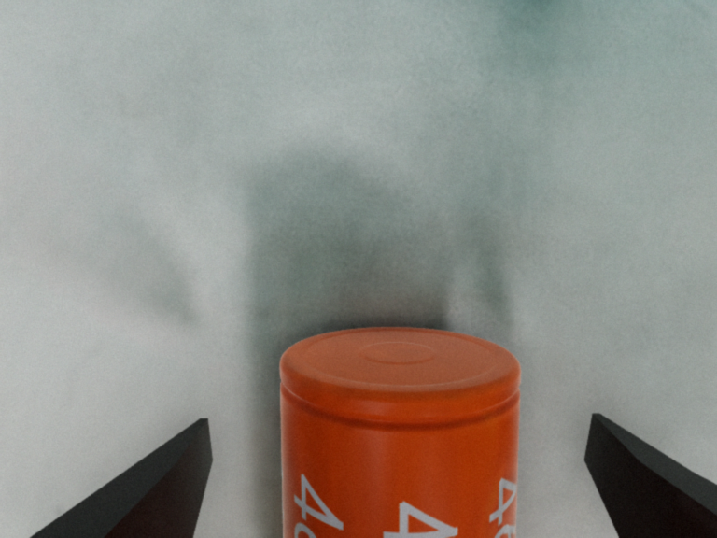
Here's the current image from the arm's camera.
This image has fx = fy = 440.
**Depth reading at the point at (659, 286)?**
110 millimetres.

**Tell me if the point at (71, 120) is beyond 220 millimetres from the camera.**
No.

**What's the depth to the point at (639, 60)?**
105 millimetres.

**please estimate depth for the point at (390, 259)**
109 millimetres.

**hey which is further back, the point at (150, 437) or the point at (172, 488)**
The point at (150, 437).

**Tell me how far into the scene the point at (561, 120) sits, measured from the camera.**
106 millimetres.

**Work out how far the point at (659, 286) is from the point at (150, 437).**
135 millimetres.

